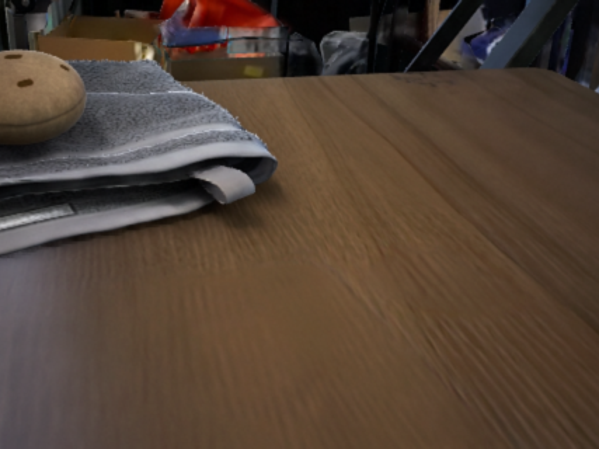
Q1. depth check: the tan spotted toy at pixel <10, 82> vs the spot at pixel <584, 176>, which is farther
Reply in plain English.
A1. The spot at pixel <584, 176> is further away.

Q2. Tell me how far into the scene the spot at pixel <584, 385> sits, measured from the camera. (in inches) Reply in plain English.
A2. About 9.5 inches from the camera.

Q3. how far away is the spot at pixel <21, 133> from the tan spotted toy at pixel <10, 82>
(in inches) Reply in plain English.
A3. Looks like 0.8 inches.

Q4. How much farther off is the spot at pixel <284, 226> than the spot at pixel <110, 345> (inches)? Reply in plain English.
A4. 3.2 inches more distance.

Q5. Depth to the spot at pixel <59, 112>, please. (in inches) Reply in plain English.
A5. That's 13.2 inches.

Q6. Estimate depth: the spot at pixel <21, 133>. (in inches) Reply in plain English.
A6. That's 13.0 inches.

